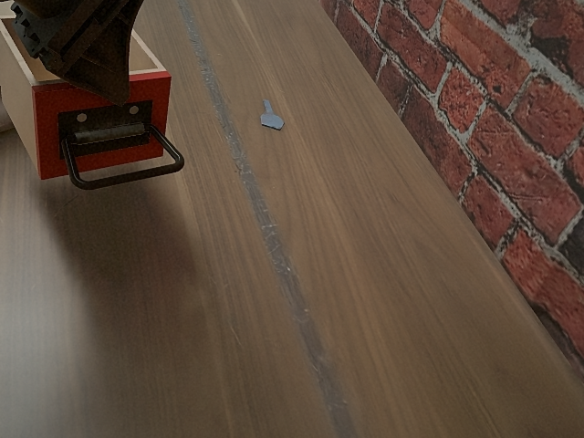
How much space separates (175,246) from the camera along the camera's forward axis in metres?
0.581

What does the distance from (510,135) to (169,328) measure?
1.404 ft

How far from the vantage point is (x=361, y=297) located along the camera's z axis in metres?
0.586

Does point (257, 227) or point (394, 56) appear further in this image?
point (394, 56)

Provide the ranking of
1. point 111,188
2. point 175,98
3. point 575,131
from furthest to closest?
point 175,98
point 111,188
point 575,131

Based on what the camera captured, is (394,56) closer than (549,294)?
No

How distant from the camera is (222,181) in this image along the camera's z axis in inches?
26.40

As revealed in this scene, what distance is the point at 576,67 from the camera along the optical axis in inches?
22.94

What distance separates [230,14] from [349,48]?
0.696 ft

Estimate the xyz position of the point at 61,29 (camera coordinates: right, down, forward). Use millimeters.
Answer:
(-155, -128, 394)

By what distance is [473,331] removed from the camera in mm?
585

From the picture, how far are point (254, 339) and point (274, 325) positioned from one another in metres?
0.026

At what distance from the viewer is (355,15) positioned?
98.6cm

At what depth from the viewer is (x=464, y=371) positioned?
54.6cm

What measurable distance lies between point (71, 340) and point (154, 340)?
67 mm

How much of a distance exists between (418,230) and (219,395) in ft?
1.053

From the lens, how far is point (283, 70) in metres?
0.892

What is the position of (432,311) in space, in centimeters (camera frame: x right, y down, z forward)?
(14.2, 9.4, 59.3)

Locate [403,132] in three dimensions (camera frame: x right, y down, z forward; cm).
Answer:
(16.0, -12.3, 83.5)

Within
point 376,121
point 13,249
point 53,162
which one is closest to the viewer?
point 53,162

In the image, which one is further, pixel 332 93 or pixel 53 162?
pixel 332 93

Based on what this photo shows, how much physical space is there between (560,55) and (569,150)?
0.325 feet

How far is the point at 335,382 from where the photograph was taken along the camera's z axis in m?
0.507
